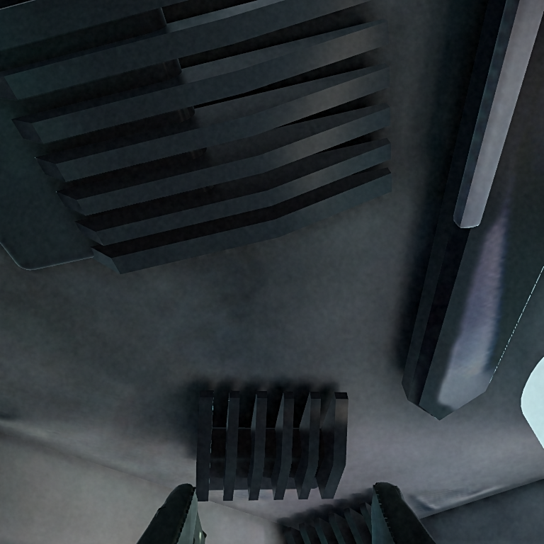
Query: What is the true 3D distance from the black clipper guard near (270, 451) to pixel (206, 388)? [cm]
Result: The distance is about 2.4 centimetres.
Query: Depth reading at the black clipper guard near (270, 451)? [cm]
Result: About 10.5 centimetres.
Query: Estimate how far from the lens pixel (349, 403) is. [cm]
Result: Roughly 11.0 centimetres from the viewpoint.
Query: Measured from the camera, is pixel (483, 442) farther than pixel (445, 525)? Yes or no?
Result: No.
